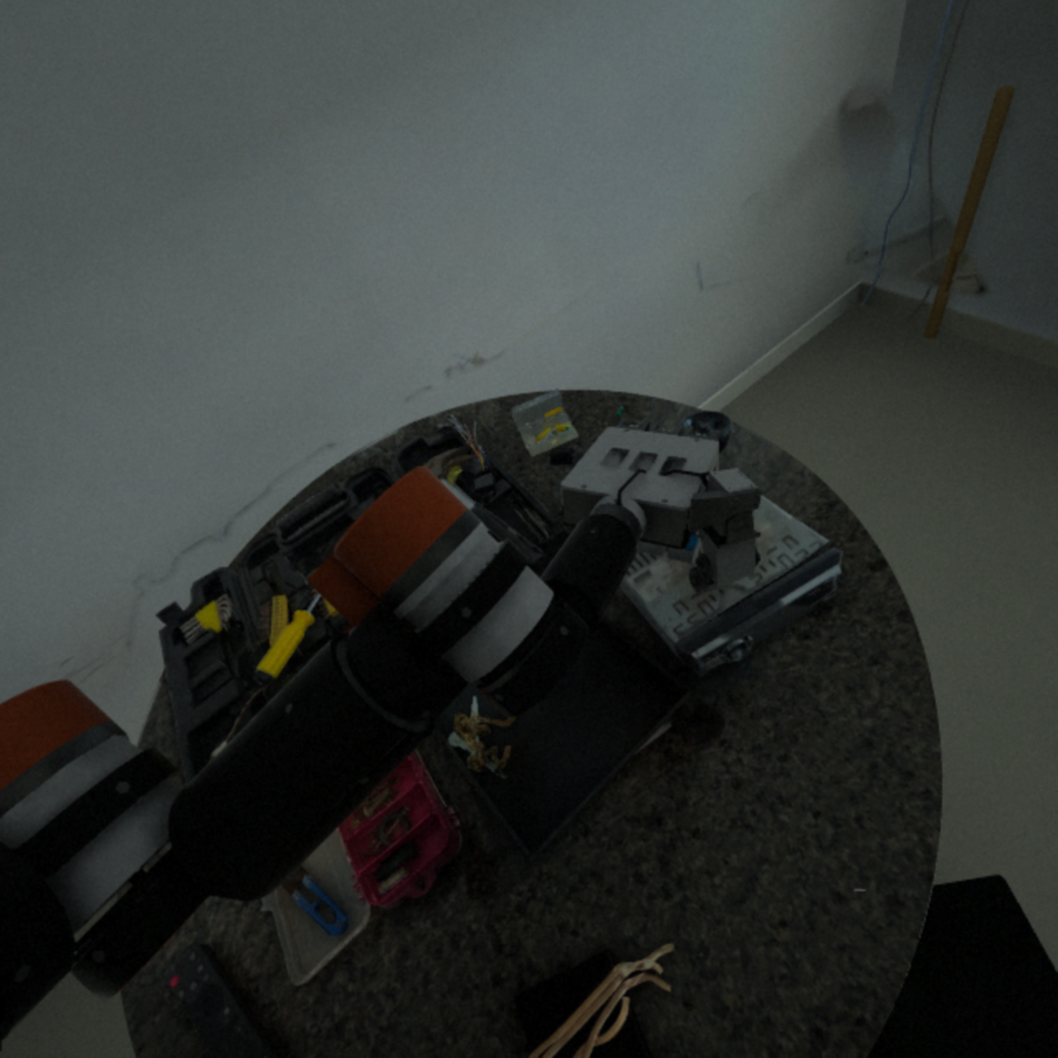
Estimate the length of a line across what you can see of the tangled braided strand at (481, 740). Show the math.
Real size ~ 5.7 cm
Edge pixels: (479, 771), (484, 717)
Apparent size = sqrt((484 - 479)**2 + (771 - 717)**2) = 54 px
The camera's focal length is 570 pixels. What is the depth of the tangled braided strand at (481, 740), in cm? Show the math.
Depth = focal length * real size / apparent size = 570 * 5.7 / 54 = 60.2 cm
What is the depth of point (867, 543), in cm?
63.0
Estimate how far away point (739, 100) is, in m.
1.203
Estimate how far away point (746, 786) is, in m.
0.529
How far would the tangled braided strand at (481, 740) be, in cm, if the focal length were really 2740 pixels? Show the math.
Depth = focal length * real size / apparent size = 2740 * 5.7 / 54 = 289.2 cm
